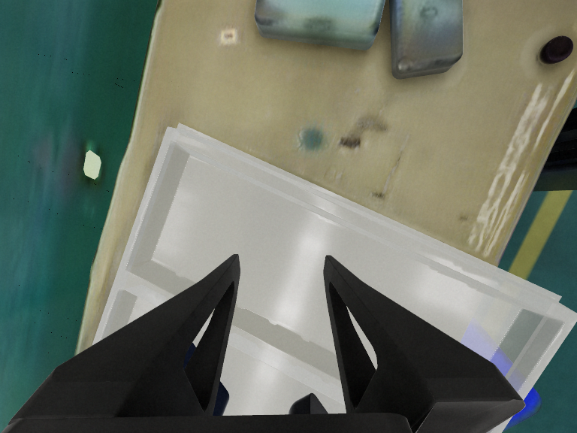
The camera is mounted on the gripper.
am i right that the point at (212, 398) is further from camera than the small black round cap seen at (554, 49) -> no
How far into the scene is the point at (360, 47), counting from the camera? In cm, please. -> roughly 14.2 cm
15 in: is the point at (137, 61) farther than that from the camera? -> no
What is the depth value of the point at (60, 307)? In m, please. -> roughly 0.223 m
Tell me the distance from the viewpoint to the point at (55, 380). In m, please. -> roughly 0.037 m
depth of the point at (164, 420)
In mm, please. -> roughly 33 mm
